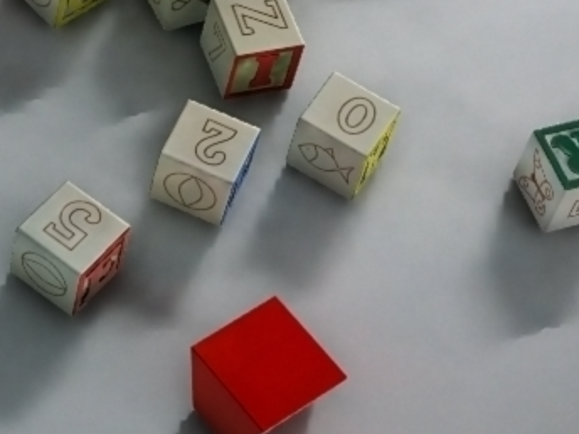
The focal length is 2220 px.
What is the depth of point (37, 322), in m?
0.821
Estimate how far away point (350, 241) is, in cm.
86.2
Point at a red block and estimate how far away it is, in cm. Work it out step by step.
Pixel: (239, 402)
Edge pixels: (196, 410), (311, 336)
Span in pixels = sqrt((311 - 196)^2 + (410 - 336)^2) = 137 px
Real span: about 5.0 cm
Depth = focal length * real span / span in pixels = 2220 * 5.0 / 137 = 81.0 cm
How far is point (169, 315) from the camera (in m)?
0.831
